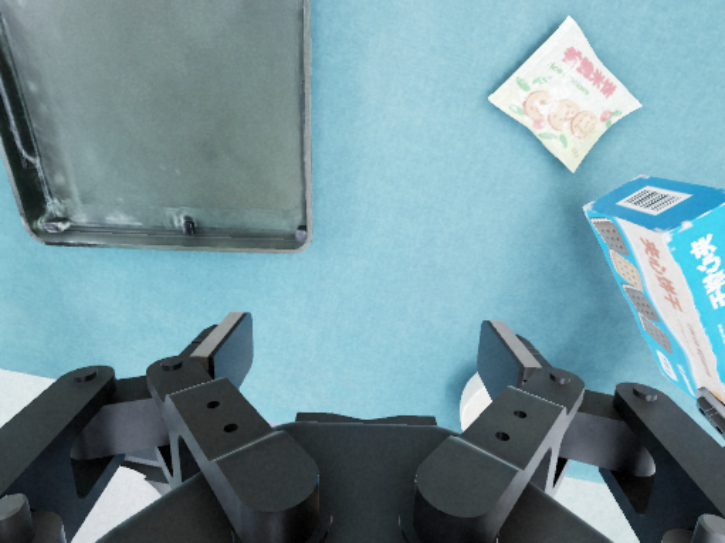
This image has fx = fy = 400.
Operator: From where this photo was taken, how far away is the spot at pixel [695, 469], in centimetres? Reply in plain English.
Robot: 7.3 centimeters from the camera.
Operator: What depth does the camera see the snack bag at pixel [551, 101] at, in centimetres? Reply in plain English.
Robot: Looks like 34.8 centimeters.
Operator: camera to the spot at pixel [217, 168] distance pls
I need it in centimetres. Reply in plain English.
Robot: That's 39.8 centimeters.
Operator: Say the depth of the spot at pixel [698, 523]. I need it in centimetres. Reply in plain English.
Robot: Roughly 6.3 centimeters from the viewpoint.
Operator: Compute the depth of the spot at pixel [82, 392] in camera coordinates. I need it in centimetres. Reply in plain English.
Robot: Around 9.1 centimeters.
Operator: Along the viewing direction, how far away is the spot at pixel [46, 247], in centimetres? Reply in plain English.
Robot: About 43.5 centimeters from the camera.
